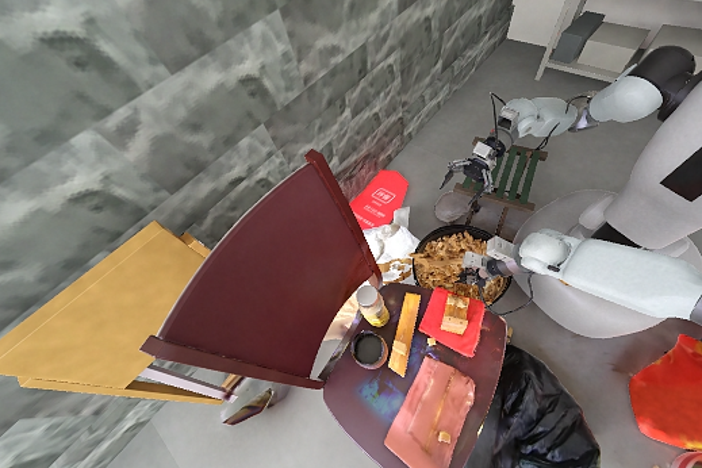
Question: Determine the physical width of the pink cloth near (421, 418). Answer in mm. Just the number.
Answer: 148

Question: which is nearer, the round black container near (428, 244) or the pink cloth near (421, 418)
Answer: pink cloth

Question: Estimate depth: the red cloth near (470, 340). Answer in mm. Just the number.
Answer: 712

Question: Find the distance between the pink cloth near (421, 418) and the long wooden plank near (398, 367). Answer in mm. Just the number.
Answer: 132

